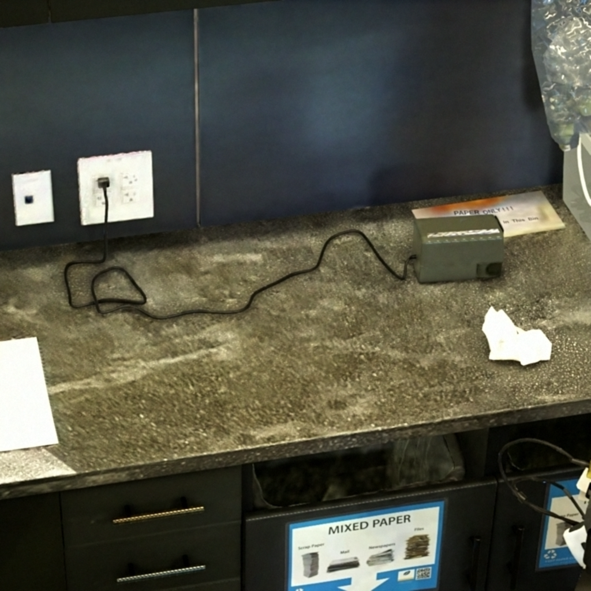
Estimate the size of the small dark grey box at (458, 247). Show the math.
Real size ≈ 17.3 cm
Edges: (411, 251), (503, 245)
Apparent size = √((503 - 411)² + (251 - 245)²) = 92 px
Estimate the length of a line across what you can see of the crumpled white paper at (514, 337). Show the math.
Real size ≈ 12.7 cm
Edges: (483, 331), (551, 344)
Apparent size = √((551 - 483)² + (344 - 331)²) = 69 px
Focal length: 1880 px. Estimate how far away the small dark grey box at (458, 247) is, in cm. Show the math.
Distance from the camera = focal length · real size / apparent size = 1880 · 17.3 / 92 = 353.5 cm
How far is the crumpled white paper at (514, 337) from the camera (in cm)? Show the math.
Distance from the camera = focal length · real size / apparent size = 1880 · 12.7 / 69 = 346.0 cm
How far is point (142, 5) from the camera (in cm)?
291.9
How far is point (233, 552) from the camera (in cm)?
327.8
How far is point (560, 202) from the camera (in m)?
3.691
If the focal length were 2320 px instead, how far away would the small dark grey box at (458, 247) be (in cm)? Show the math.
Distance from the camera = focal length · real size / apparent size = 2320 · 17.3 / 92 = 436.3 cm
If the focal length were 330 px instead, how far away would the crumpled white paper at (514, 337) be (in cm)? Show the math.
Distance from the camera = focal length · real size / apparent size = 330 · 12.7 / 69 = 60.7 cm
